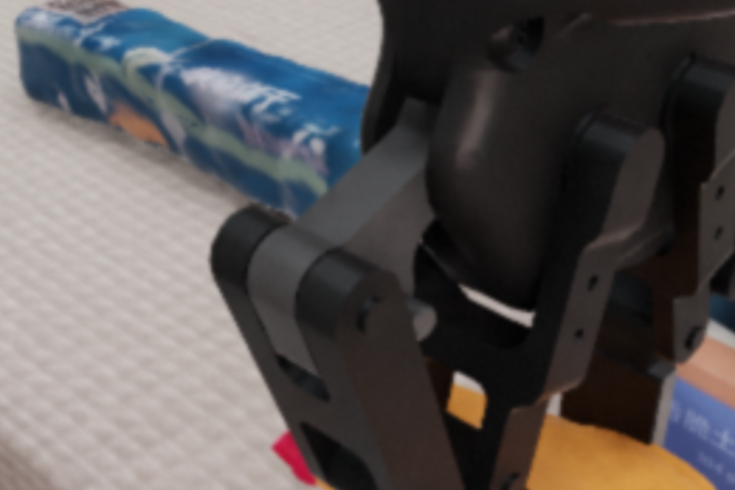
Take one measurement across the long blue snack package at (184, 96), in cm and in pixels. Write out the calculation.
Real size ≈ 4.8 cm
Opposite edges: (166, 149), (206, 37)
Apparent size = √((206 - 166)² + (149 - 37)²) = 119 px
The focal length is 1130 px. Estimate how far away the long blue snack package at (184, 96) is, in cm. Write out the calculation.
Depth = focal length · real size / apparent size = 1130 · 4.8 / 119 = 45.6 cm
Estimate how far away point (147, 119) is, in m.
0.47
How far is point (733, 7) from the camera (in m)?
0.13
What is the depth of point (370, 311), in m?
0.14
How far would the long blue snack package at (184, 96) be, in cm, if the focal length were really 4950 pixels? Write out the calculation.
Depth = focal length · real size / apparent size = 4950 · 4.8 / 119 = 199.7 cm
